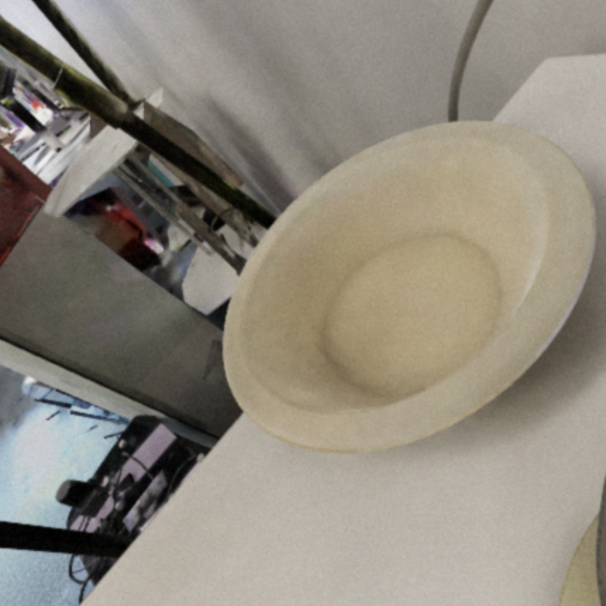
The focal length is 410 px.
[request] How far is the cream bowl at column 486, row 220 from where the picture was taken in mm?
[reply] Somewhere near 183 millimeters.
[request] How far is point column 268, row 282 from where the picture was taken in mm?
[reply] Somewhere near 217 millimeters.
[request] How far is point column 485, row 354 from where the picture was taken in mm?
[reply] Somewhere near 115 millimeters.
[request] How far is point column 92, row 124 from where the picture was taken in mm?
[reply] Somewhere near 1248 millimeters.
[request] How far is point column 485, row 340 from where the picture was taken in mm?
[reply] Somewhere near 158 millimeters.
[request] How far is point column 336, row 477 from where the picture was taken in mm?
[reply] Somewhere near 163 millimeters.
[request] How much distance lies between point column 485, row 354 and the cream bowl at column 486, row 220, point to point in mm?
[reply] The distance is about 90 millimeters.
